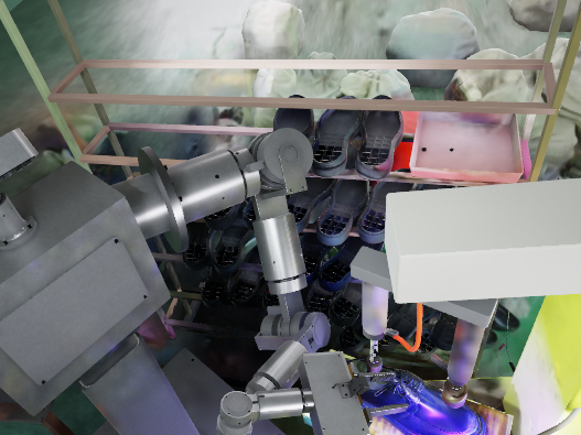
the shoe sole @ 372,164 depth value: 119 centimetres
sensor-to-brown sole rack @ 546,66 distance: 109 centimetres
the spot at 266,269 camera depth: 113 centimetres
